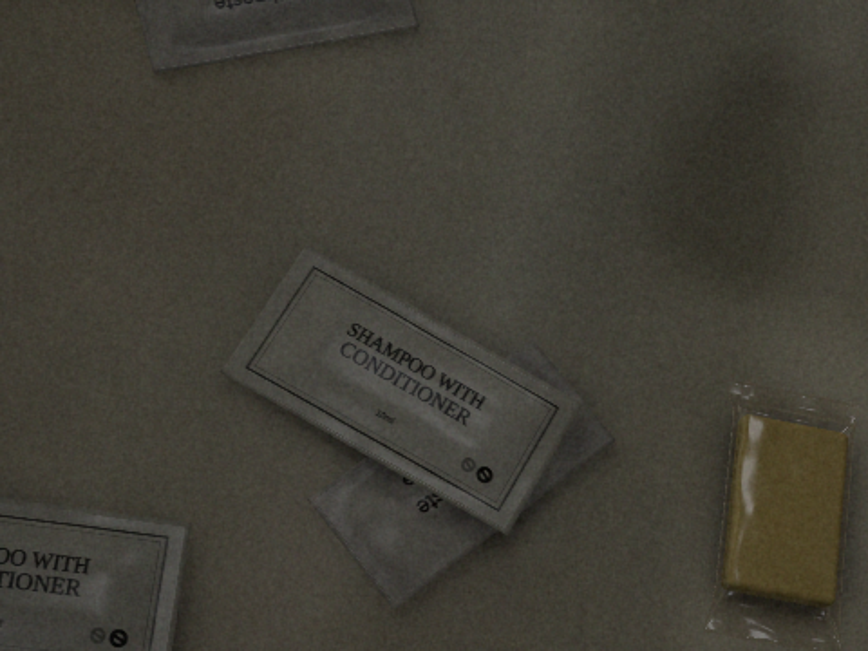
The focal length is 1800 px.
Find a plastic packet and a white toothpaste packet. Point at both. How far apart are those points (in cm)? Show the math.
Plastic packet: pixel (753, 586), depth ≈ 51.6 cm
White toothpaste packet: pixel (382, 532), depth ≈ 50.5 cm
Difference in the image plane ≈ 10.7 cm
Depth difference = 51.6 - 50.5 = 1.1 cm
Total distance = sqrt(difference in the image plane^2 + depth difference^2) = sqrt(10.7^2 + 1.1^2) = 10.8 cm
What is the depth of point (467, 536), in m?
0.51
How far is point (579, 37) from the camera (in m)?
0.57
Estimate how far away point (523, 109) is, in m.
0.56
